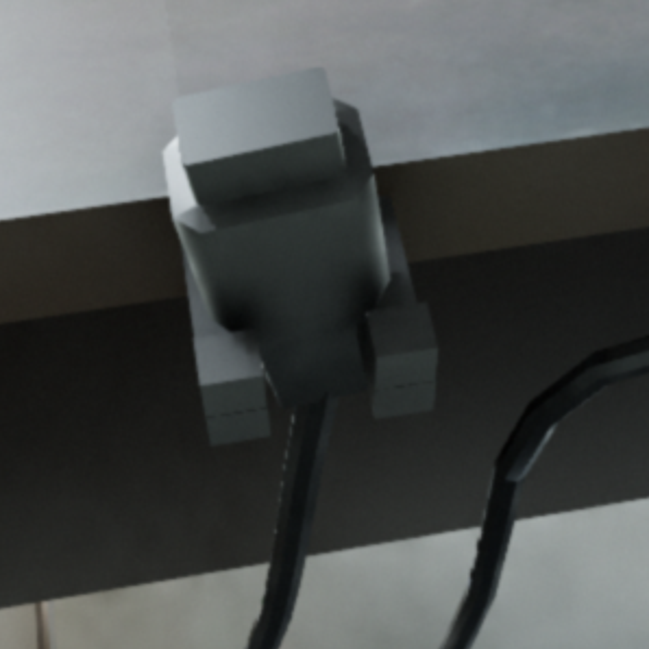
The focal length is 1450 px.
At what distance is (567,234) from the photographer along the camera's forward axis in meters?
0.220

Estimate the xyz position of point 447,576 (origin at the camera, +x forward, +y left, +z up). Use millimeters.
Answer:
(964, -81, -166)

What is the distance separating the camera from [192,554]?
1.646 ft

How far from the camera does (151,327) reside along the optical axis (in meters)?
0.376

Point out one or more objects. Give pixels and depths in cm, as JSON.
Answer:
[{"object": "black cable", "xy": [268, 637], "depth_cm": 28.7}, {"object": "grey plug", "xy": [247, 144], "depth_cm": 16.1}]

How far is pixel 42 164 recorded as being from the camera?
0.199 m

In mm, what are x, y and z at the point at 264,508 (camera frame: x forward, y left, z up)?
(481, 20, -61)

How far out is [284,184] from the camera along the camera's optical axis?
0.166 metres

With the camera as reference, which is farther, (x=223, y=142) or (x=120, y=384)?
(x=120, y=384)

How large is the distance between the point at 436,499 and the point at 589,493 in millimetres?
58

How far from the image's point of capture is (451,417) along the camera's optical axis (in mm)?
448

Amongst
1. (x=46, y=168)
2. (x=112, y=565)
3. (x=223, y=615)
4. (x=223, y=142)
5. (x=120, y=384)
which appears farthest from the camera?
(x=223, y=615)

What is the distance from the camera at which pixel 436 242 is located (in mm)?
216

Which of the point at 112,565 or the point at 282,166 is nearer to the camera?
the point at 282,166

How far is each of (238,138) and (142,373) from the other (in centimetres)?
23.9

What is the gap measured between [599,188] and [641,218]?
12 millimetres

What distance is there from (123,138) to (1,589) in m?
0.329

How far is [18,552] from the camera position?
47.6 cm
